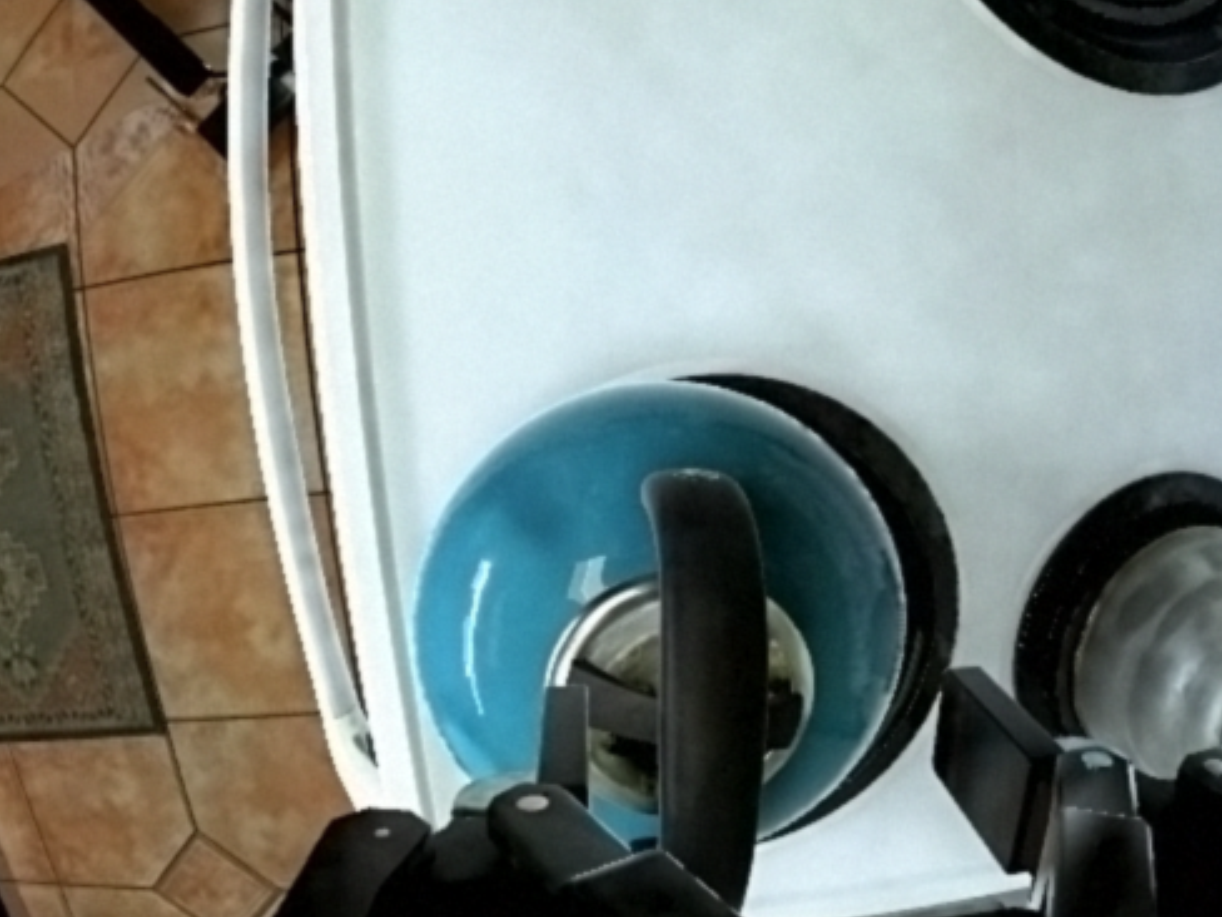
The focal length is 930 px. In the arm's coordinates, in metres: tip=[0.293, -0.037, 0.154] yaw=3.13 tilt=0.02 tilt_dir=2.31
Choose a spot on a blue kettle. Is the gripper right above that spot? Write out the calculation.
Blue kettle: pixel (609, 497)
Spot straight below the gripper: (701, 578)
Gap right in the image ≈ -0.020 m
Gap up in the image ≈ 0.005 m
Image right, in the arm's axes = (cos(yaw), sin(yaw)) = (cos(3.13), sin(3.13)) = (-1.000, 0.012)
Image up, in the arm's axes = (-sin(yaw), cos(yaw)) = (-0.012, -1.000)
Move = gap right * image right + gap up * image up = -0.020 * (-1.000, 0.012) + 0.005 * (-0.012, -1.000) = (0.020, -0.005) m
Goal = tip + move = (0.293, -0.037) + (0.020, -0.005) = (0.313, -0.042) m
Distance to move = sqrt(0.020^2 + (-0.005)^2) = 0.021 m
Lined up (within 0.02 m)? 0.021 >= 0.02, so no
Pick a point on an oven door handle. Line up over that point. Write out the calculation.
Oven door handle: pixel (316, 610)
Spot straight below the gripper: (701, 578)
Gap right in the image ≈ -0.174 m
Gap up in the image ≈ -0.093 m
Image right, in the arm's axes = (cos(yaw), sin(yaw)) = (cos(3.13), sin(3.13)) = (-1.000, 0.012)
Image up, in the arm's axes = (-sin(yaw), cos(yaw)) = (-0.012, -1.000)
Move = gap right * image right + gap up * image up = -0.174 * (-1.000, 0.012) + (-0.093) * (-0.012, -1.000) = (0.175, 0.091) m
Goal = tip + move = (0.293, -0.037) + (0.175, 0.091) = (0.468, 0.054) m
Distance to move = sqrt(0.175^2 + 0.091^2) = 0.197 m
Lined up before the move (within 0.02 m)? 0.197 >= 0.02, so no
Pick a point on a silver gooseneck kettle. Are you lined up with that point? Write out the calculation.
Silver gooseneck kettle: pixel (1163, 697)
Spot straight below the gripper: (701, 578)
Gap right in the image ≈ 0.239 m
Gap up in the image ≈ -0.102 m
Image right, in the arm's axes = (cos(yaw), sin(yaw)) = (cos(3.13), sin(3.13)) = (-1.000, 0.012)
Image up, in the arm's axes = (-sin(yaw), cos(yaw)) = (-0.012, -1.000)
Move = gap right * image right + gap up * image up = 0.239 * (-1.000, 0.012) + (-0.102) * (-0.012, -1.000) = (-0.238, 0.105) m
Goal = tip + move = (0.293, -0.037) + (-0.238, 0.105) = (0.055, 0.068) m
Distance to move = sqrt((-0.238)^2 + 0.105^2) = 0.260 m
Lined up (within 0.02 m)? 0.260 >= 0.02, so no
